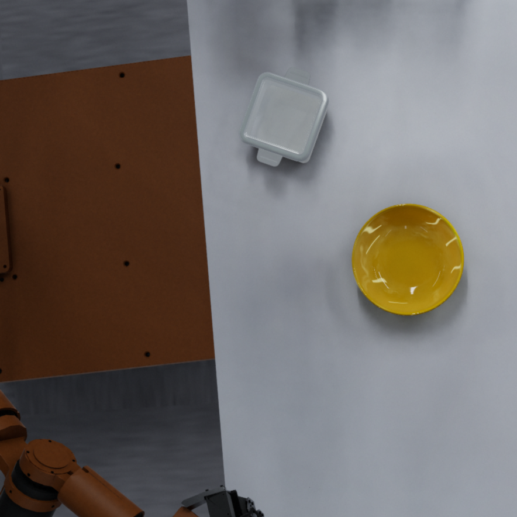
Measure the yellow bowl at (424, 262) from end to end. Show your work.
Real size ≈ 15.0 cm
Edges: (368, 299), (447, 219)
Apparent size = sqrt((447 - 368)^2 + (299 - 219)^2) = 112 px
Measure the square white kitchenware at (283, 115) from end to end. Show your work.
Real size ≈ 13.7 cm
Edges: (266, 164), (300, 69)
Apparent size = sqrt((300 - 266)^2 + (164 - 69)^2) = 101 px
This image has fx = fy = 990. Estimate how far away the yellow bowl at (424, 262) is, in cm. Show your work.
Distance = focal length * real size / apparent size = 990 * 15.0 / 112 = 132.6 cm
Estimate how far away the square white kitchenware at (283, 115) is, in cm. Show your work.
Distance = focal length * real size / apparent size = 990 * 13.7 / 101 = 134.3 cm
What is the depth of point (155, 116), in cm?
189.4
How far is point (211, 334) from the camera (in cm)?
185.7
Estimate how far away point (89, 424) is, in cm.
217.5
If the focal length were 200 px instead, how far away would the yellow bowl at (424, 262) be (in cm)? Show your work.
Distance = focal length * real size / apparent size = 200 * 15.0 / 112 = 26.8 cm
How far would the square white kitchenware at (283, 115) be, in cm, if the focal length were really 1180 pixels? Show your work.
Distance = focal length * real size / apparent size = 1180 * 13.7 / 101 = 160.1 cm
